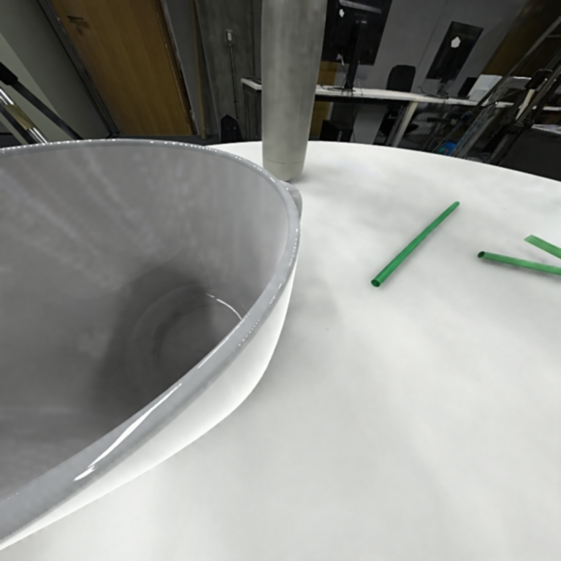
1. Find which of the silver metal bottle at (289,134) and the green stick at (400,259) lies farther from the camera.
the silver metal bottle
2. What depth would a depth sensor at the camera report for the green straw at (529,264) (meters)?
0.173 m
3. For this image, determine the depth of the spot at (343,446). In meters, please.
0.085 m
